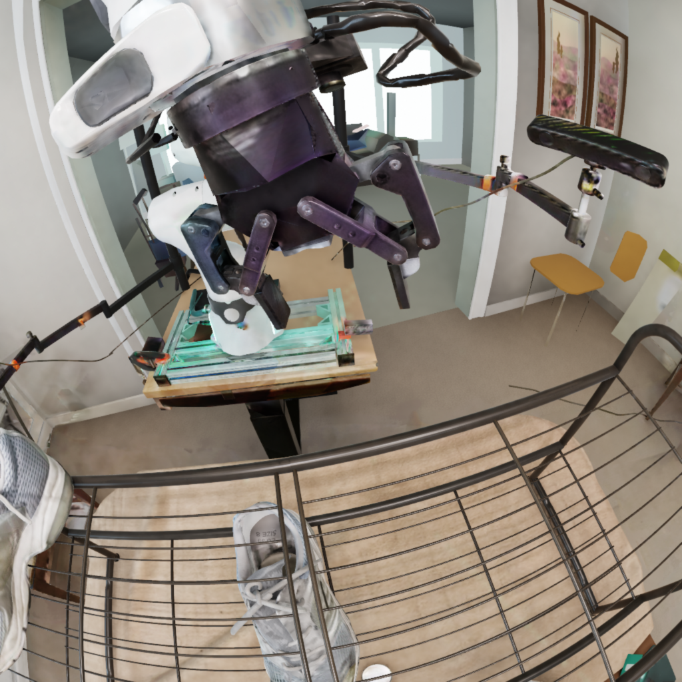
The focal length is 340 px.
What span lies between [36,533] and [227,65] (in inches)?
14.60

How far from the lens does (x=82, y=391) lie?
4.986 ft

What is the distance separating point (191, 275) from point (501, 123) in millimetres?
1555

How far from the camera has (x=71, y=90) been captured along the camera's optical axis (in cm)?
6.8

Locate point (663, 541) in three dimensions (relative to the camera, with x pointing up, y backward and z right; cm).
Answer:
(-91.0, -83.0, 145.9)

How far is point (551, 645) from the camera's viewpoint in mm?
135

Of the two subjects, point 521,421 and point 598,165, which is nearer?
point 598,165

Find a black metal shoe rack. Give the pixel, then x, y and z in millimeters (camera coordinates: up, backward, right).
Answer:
(549,394), at (-55, -299, 213)

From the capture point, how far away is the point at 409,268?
0.648 feet

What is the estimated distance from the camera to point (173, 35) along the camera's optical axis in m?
0.08

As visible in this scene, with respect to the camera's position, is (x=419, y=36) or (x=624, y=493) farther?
(x=624, y=493)

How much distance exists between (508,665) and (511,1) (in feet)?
7.04

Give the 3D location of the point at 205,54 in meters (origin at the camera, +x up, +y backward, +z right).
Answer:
(0.105, -0.086, -0.050)

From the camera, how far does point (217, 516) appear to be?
0.52m

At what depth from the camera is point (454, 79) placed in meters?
0.20

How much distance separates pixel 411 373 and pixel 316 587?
161.5cm

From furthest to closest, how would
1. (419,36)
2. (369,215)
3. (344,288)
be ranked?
(344,288) > (419,36) > (369,215)

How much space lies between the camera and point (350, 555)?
457 mm
